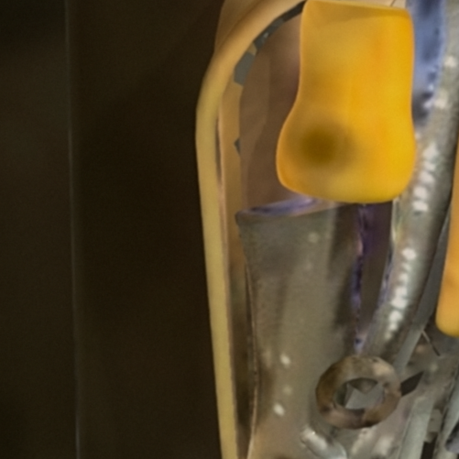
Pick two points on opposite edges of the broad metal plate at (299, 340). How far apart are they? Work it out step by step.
Actual size ≈ 2.6 cm
Opposite edges: (253, 343), (356, 338)
Size in pixels = √((356 - 253)² + (343 - 338)²) = 103 px
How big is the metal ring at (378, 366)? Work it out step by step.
Actual size ≈ 2.2 cm
Opposite edges: (316, 397), (400, 387)
Size in pixels = √((400 - 316)² + (397 - 387)²) = 85 px
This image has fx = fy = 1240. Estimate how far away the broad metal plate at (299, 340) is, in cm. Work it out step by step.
Distance from the camera = focal length · actual size / size in pixels = 1240 · 2.6 / 103 = 31.3 cm
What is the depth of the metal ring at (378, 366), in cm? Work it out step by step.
Distance from the camera = focal length · actual size / size in pixels = 1240 · 2.2 / 85 = 32.1 cm
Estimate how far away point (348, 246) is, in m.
0.300
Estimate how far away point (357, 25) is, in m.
0.258
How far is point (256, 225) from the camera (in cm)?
29.2
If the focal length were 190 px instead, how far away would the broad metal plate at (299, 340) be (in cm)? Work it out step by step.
Distance from the camera = focal length · actual size / size in pixels = 190 · 2.6 / 103 = 4.8 cm
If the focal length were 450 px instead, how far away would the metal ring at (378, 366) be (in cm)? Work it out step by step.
Distance from the camera = focal length · actual size / size in pixels = 450 · 2.2 / 85 = 11.6 cm
